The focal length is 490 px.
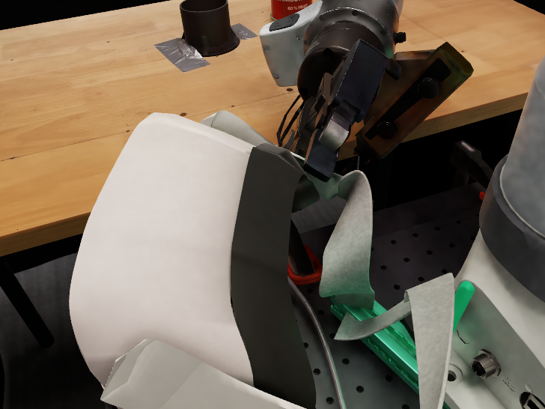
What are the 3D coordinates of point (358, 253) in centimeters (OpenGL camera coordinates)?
(5.8, -3.3, -33.1)

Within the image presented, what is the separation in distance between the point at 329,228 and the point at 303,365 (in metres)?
0.295

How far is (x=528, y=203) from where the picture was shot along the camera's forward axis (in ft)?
0.846

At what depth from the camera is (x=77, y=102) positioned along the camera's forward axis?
714 mm

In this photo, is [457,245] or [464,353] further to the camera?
[457,245]

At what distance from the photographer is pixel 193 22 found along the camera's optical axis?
784 millimetres

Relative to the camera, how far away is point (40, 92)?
0.742m

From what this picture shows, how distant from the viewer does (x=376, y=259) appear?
18.58 inches

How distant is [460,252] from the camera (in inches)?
18.63

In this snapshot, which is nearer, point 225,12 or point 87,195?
point 87,195

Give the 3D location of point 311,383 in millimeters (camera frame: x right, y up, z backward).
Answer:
(19, -88, -240)

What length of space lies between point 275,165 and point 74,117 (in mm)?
504

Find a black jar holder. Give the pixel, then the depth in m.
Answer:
(206, 19), 0.779 m

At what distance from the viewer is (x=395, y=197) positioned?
1.599m

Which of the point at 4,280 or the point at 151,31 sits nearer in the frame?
the point at 151,31

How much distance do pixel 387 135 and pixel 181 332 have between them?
1.115 feet

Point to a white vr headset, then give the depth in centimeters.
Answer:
(145, 295), 20.7 centimeters

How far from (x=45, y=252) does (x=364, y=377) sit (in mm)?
1485

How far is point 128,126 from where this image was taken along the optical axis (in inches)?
26.01
